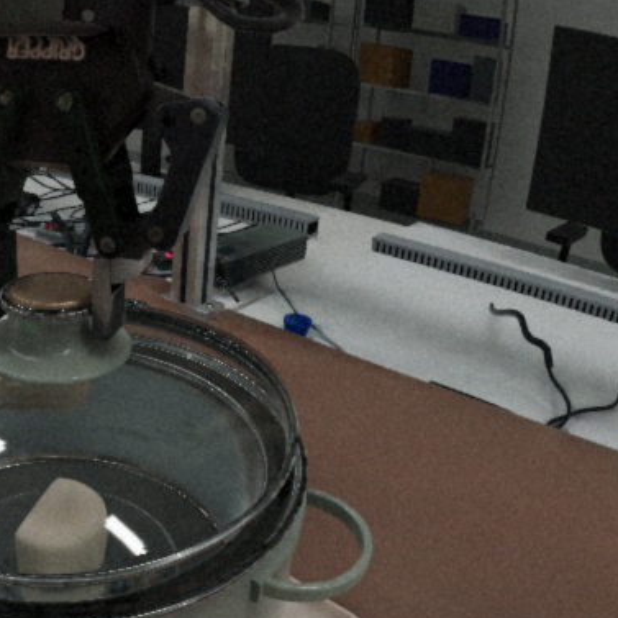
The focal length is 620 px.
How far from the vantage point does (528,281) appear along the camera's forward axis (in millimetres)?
1020

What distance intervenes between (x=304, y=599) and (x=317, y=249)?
3.118ft

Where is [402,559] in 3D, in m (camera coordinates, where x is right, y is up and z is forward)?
(0.071, -0.182, 0.428)

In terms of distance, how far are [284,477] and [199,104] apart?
0.148 meters

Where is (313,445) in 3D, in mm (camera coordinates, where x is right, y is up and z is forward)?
(6, -121, 549)

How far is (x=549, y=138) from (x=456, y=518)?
818 millimetres

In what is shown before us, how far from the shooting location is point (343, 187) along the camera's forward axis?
1909 mm

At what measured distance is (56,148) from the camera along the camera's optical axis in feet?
0.713

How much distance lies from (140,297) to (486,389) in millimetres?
445

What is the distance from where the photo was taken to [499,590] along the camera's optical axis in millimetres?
405

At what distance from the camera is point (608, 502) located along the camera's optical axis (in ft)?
1.676

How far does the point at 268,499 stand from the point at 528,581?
288 mm

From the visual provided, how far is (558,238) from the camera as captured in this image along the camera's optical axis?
5.529 feet

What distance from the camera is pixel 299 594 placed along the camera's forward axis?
0.754ft

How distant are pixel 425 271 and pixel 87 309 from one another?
88.9 centimetres

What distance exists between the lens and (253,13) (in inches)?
49.36

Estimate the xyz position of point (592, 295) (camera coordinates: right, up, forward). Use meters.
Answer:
(0.486, 0.021, 0.994)

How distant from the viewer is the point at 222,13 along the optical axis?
0.629ft
